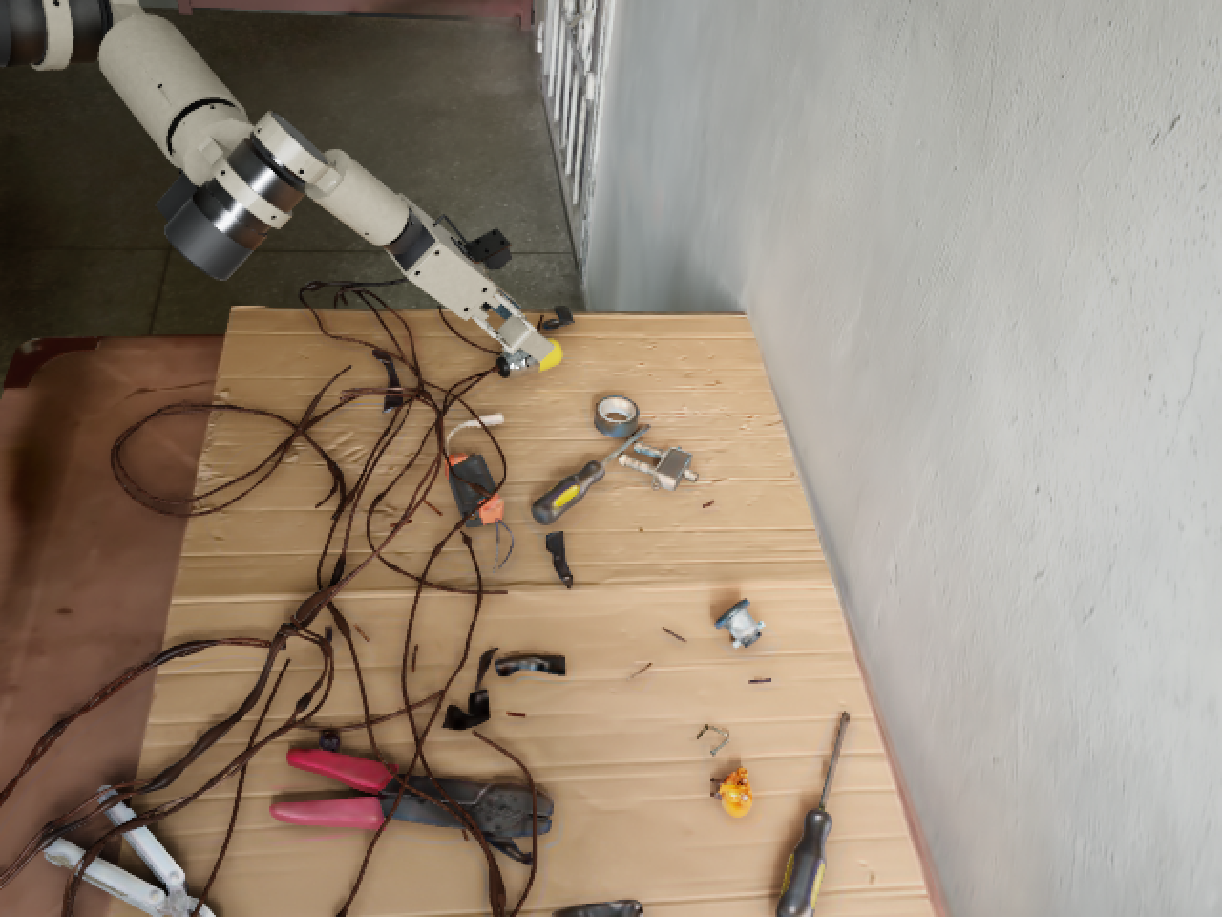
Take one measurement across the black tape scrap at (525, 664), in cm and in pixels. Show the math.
Real size: about 5.3 cm
Edge pixels: (495, 664), (564, 664)
Size in pixels = 564 - 495 = 69 px
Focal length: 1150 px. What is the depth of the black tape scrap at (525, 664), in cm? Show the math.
Depth = focal length * real size / size in pixels = 1150 * 5.3 / 69 = 88.3 cm
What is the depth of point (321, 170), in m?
0.839
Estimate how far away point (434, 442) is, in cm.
104.6
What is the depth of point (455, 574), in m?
0.939
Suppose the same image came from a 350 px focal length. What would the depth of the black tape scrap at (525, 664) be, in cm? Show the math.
Depth = focal length * real size / size in pixels = 350 * 5.3 / 69 = 26.9 cm
